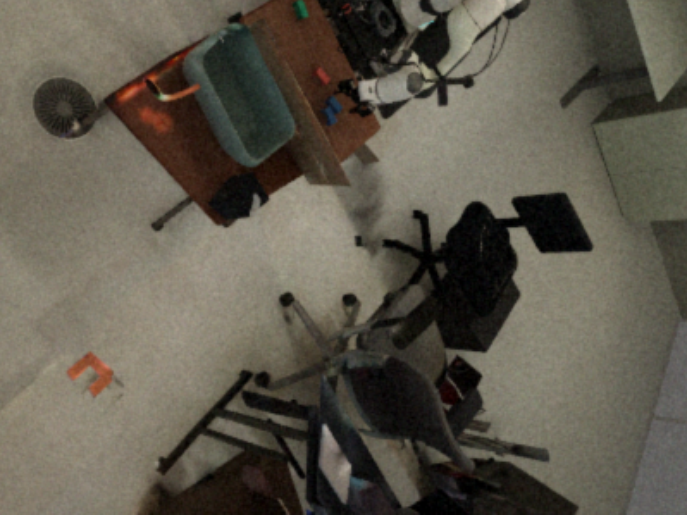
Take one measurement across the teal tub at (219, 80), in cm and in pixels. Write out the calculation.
Real size ~ 40.0 cm
Edge pixels: (192, 49), (263, 159)
Apparent size = sqrt((263 - 192)**2 + (159 - 49)**2) = 131 px
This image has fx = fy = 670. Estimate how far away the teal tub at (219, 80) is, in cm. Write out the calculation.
Distance = focal length * real size / apparent size = 670 * 40.0 / 131 = 204.6 cm
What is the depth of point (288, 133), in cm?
225.3
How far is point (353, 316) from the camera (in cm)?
329.1
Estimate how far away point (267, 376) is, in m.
3.003
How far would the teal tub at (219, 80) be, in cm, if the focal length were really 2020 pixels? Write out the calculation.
Distance = focal length * real size / apparent size = 2020 * 40.0 / 131 = 616.8 cm
